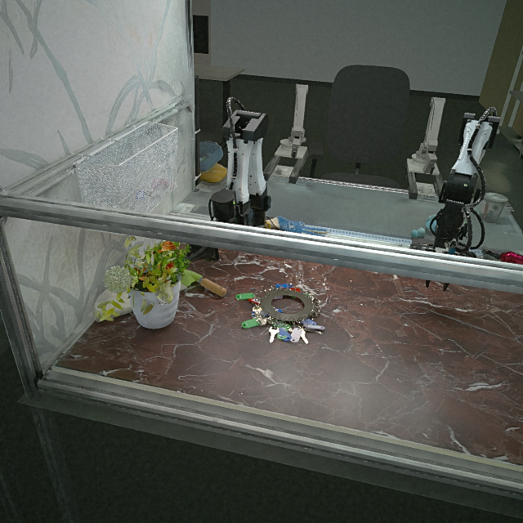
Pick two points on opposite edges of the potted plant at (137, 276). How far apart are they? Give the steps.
Actual size ≈ 16.2 cm
Endpoints: (109, 268), (179, 289)
Size in the image = √((179 − 109)² + (289 − 268)²) = 73 px
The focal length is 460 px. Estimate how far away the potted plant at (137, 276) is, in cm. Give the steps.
Depth = focal length × actual size ÷ size in the image = 460 × 16.2 ÷ 73 = 102.1 cm
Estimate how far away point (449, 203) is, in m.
1.080
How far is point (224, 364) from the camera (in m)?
0.992
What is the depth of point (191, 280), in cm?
124.4
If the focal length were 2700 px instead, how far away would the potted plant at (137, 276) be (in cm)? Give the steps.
Depth = focal length × actual size ÷ size in the image = 2700 × 16.2 ÷ 73 = 599.2 cm
